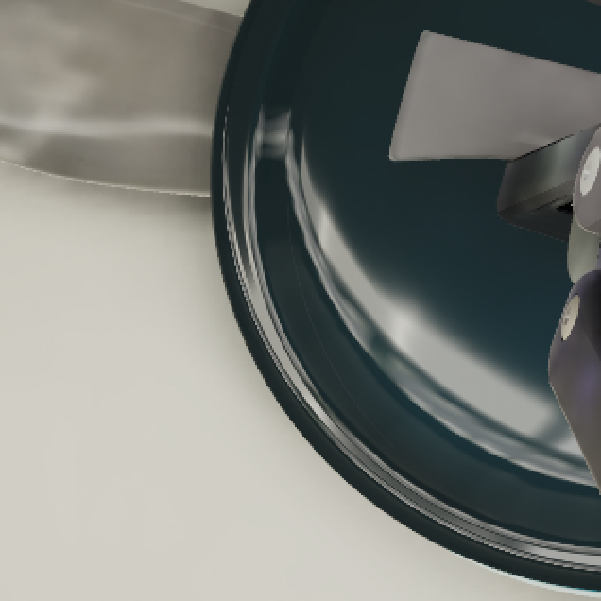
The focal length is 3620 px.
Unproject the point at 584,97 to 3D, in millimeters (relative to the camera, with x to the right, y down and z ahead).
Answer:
(36, -26, 454)

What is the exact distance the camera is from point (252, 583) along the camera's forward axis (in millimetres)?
494

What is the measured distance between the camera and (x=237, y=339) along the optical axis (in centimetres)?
50.1

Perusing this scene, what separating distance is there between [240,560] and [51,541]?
0.086 ft

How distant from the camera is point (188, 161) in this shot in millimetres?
484

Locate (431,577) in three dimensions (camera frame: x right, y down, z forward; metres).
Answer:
(0.018, 0.038, 0.492)

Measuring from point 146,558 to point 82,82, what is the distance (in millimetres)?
66

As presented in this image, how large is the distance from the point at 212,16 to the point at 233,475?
63mm

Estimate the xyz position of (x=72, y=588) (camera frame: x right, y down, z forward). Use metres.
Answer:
(-0.031, 0.039, 0.496)

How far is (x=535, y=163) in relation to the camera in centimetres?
42.1

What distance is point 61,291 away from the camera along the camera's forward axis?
1.654 feet

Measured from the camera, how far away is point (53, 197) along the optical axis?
0.507m

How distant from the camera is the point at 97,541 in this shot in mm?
497

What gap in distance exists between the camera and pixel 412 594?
1.615 feet

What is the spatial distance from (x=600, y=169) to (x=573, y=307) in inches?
0.68

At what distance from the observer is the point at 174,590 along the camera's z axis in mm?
495
